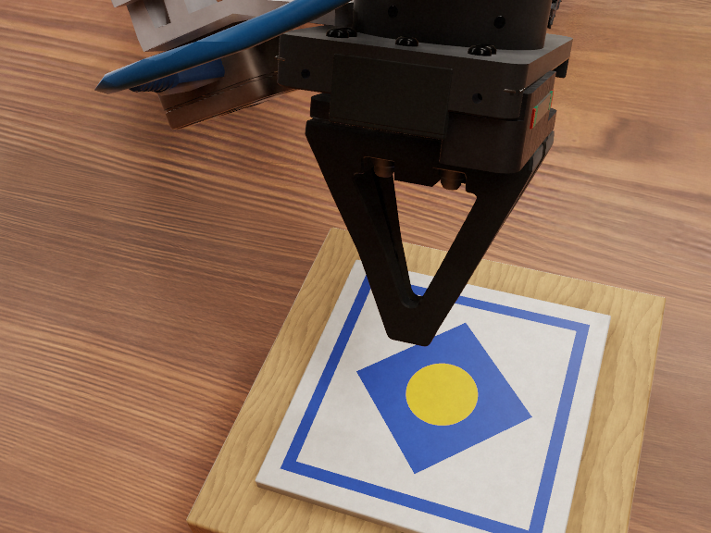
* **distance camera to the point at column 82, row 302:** 20.0 inches
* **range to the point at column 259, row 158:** 22.6 inches
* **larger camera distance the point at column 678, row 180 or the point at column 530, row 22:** the point at column 678, row 180
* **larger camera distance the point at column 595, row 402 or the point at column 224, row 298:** the point at column 224, row 298
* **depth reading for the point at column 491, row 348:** 14.5 inches
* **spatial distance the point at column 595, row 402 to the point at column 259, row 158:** 12.0 inches
